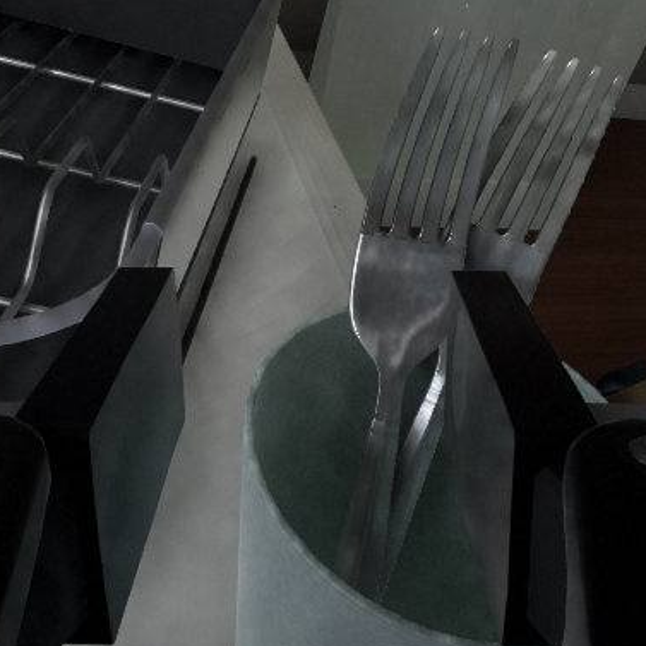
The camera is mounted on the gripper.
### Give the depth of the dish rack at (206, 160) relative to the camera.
Around 25.9 cm.

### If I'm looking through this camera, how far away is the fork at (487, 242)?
Around 19.2 cm.

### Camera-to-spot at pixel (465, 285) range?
Around 8.9 cm.

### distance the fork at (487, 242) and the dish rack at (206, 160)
Around 10.9 cm.

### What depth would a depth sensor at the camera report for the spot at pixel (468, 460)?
Around 8.3 cm.

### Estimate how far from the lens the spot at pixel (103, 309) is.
Around 8.2 cm.

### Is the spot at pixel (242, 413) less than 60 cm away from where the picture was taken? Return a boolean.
True

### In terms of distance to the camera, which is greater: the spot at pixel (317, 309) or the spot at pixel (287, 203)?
The spot at pixel (287, 203).

